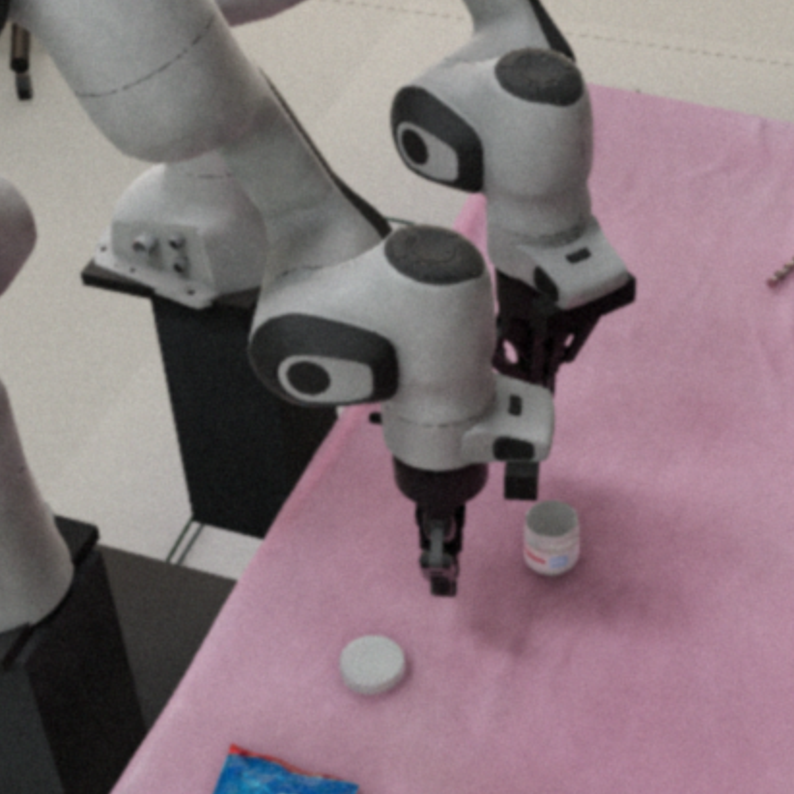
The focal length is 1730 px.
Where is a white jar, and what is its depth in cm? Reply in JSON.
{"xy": [555, 522], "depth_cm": 154.2}
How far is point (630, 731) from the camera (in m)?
1.396
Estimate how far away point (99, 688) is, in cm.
164.5
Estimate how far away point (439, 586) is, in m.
1.430
